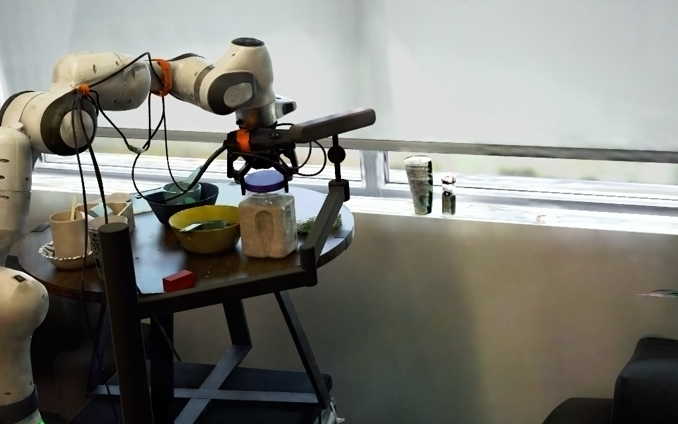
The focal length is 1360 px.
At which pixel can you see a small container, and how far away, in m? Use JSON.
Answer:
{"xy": [446, 205], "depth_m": 3.676}

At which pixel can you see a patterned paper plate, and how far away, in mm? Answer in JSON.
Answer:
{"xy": [45, 250], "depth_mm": 2986}

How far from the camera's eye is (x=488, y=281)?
3.692m

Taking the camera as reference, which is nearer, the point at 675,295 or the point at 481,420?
the point at 675,295

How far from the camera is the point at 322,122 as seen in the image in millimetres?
2284

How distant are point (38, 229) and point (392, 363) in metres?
1.166

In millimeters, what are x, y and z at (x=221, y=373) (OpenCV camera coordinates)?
(-291, 401, 3364)

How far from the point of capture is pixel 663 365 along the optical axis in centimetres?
334.5

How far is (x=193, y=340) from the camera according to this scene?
4.151 metres

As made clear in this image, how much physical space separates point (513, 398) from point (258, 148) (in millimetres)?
1385

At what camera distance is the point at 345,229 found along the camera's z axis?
3.068m

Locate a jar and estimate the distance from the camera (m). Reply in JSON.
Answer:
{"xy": [259, 232], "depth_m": 2.908}

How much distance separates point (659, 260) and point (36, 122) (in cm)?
175.6

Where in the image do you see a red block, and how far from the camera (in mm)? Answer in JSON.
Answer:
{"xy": [169, 283], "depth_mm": 2754}

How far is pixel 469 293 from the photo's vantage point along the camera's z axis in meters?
3.727

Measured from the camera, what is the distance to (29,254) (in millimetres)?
3061

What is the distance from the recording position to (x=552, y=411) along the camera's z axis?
3.606 m

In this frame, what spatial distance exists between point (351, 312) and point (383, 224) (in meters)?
0.298

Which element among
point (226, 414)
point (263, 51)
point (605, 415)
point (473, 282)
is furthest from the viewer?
point (473, 282)

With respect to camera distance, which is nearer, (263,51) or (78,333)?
(263,51)

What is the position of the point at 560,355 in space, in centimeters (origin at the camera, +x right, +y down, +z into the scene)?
(60.0, 38.8, 368.0)

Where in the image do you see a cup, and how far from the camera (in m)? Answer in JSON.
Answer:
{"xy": [420, 171], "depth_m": 3.659}
